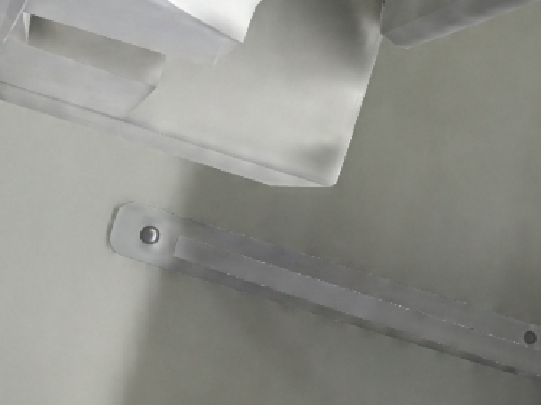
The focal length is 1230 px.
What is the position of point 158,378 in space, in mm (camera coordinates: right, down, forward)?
(-61, 95, 673)

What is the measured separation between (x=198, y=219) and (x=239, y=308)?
54 mm

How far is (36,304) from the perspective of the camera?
0.660 metres

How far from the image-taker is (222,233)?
0.675 m

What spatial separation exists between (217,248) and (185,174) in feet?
0.145

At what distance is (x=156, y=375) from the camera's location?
0.673m

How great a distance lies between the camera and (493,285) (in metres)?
0.707

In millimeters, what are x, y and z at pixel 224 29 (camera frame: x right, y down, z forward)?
(-7, -26, 181)

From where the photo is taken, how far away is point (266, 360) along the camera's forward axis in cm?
68.4

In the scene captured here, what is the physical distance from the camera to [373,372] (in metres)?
0.696

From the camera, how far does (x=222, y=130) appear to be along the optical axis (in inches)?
16.25

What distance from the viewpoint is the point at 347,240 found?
69.1 cm

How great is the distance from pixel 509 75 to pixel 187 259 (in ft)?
0.695

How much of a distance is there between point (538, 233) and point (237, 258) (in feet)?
0.579

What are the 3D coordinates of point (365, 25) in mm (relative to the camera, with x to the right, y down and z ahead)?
(32, -61, 421)

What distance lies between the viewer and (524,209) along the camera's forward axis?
71.0 cm
